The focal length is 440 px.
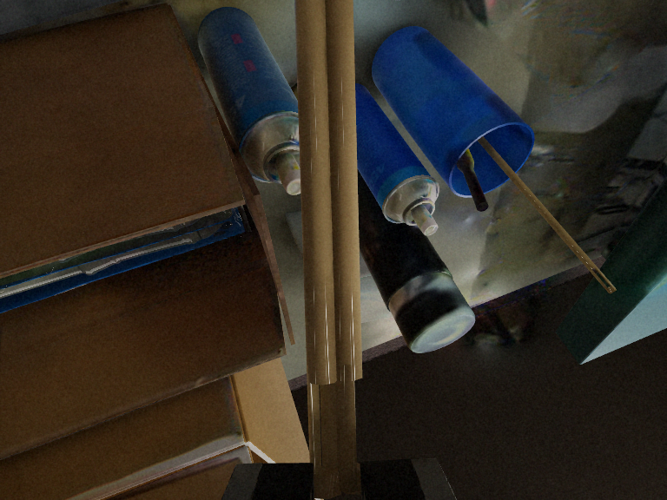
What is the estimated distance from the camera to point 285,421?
57.5cm

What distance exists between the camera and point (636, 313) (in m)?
0.70

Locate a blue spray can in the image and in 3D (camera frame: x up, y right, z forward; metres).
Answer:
[406, 181], at (0.055, 0.058, 0.349)

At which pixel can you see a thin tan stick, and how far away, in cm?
[534, 202], 35.4 cm

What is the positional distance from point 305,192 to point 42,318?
397 millimetres

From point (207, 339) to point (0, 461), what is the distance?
0.18 m

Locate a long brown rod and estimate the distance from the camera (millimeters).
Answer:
[349, 299], 81 millimeters

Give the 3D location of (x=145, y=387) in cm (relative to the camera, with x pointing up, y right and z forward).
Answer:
(-10.9, -14.9, 34.7)

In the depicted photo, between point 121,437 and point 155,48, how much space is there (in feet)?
0.95

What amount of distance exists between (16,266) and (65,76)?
14.9 cm

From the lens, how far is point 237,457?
0.33 m

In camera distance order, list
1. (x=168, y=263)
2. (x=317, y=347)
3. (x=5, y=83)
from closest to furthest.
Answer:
(x=317, y=347), (x=5, y=83), (x=168, y=263)

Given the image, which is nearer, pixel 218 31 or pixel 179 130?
pixel 179 130

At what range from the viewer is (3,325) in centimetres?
37.9

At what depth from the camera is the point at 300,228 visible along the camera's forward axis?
53.3 cm

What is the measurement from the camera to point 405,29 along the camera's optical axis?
1.326 feet

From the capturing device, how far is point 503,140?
37.6 cm

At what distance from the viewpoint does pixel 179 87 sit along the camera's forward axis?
0.28 m

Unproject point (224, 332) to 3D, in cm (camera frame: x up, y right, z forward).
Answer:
(-7.0, -9.1, 36.6)

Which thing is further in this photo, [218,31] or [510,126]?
[510,126]
